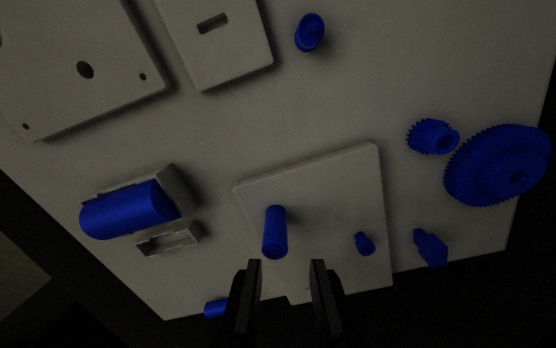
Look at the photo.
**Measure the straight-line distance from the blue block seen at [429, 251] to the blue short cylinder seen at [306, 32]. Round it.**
Around 18 centimetres.

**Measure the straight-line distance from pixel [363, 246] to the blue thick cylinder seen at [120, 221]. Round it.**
Around 17 centimetres.

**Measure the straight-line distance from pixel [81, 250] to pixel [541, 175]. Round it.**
Around 39 centimetres.

